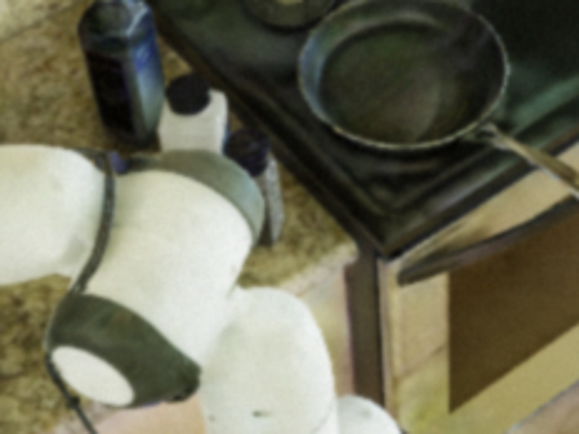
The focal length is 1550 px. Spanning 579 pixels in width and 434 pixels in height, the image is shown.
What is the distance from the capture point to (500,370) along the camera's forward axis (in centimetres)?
234.1

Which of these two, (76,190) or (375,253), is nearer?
(76,190)

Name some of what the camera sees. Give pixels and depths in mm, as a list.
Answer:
- dark glass bottle [131,73]: 1971 mm
- frying pan [370,68]: 2065 mm

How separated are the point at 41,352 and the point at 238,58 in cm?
49.5

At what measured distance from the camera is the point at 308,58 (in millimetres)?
2038

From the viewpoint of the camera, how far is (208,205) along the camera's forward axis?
1196 mm

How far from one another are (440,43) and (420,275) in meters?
0.33

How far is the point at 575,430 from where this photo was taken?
269.8cm

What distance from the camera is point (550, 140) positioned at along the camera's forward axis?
1989mm

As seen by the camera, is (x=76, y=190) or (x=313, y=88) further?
(x=313, y=88)

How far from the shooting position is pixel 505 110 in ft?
6.67

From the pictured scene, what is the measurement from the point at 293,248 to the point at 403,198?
15.3cm

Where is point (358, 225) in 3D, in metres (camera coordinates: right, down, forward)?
(0.086, 0.011, 1.944)

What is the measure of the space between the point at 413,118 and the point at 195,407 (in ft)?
1.55

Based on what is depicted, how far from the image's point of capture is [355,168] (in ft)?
6.53

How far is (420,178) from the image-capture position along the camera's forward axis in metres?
1.97

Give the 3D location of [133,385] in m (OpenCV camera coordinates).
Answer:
(-0.112, 0.121, 1.142)
